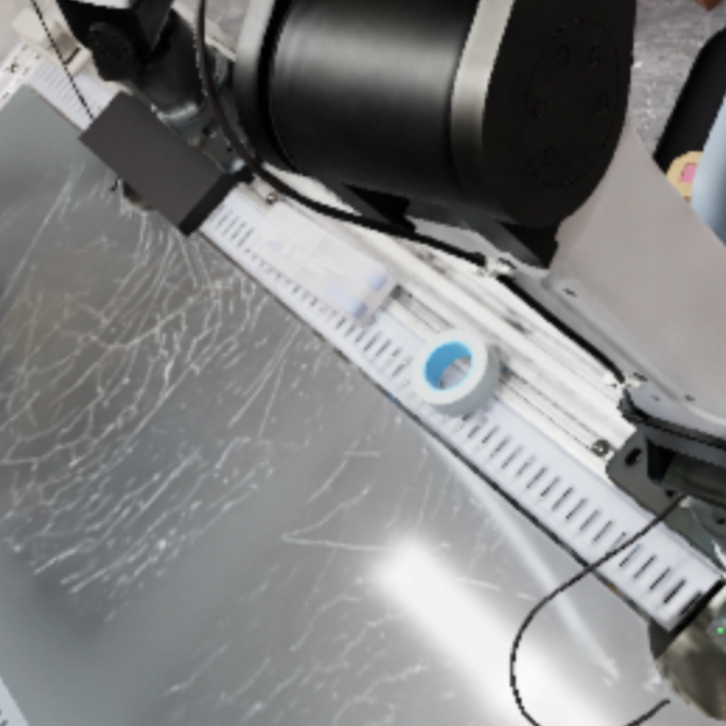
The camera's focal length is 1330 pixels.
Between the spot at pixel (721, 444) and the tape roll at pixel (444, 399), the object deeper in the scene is the tape roll at pixel (444, 399).
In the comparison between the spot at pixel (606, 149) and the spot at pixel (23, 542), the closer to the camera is the spot at pixel (606, 149).
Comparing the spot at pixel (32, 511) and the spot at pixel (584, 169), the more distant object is the spot at pixel (32, 511).
